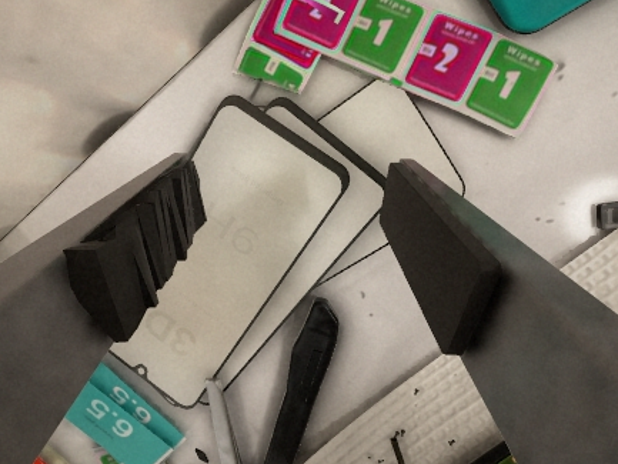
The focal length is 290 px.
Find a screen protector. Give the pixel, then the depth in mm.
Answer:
(356, 200), 134 mm

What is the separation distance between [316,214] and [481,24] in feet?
0.35

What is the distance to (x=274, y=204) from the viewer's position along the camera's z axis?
5.36 inches

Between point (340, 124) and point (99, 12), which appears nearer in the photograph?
point (99, 12)

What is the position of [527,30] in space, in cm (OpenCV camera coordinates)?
(8.8, -8.2, 12.1)

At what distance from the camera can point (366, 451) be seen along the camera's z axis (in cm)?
15.3

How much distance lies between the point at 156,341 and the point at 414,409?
0.14 m

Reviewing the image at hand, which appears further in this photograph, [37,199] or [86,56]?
[37,199]

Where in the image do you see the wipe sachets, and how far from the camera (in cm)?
[276, 54], 13.4 cm

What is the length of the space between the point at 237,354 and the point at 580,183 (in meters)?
0.18

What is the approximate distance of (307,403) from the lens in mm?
148

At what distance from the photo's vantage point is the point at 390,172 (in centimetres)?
8.0

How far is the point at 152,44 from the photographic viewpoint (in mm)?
122

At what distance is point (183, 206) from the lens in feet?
0.23

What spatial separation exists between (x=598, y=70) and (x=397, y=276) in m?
0.12

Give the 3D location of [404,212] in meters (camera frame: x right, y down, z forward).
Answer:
(0.022, -0.005, 0.069)

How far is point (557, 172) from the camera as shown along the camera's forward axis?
0.13 meters

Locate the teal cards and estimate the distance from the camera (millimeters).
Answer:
[106, 420], 166 millimeters

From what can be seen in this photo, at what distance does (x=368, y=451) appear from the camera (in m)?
0.15

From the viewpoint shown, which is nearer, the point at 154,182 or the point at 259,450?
the point at 154,182
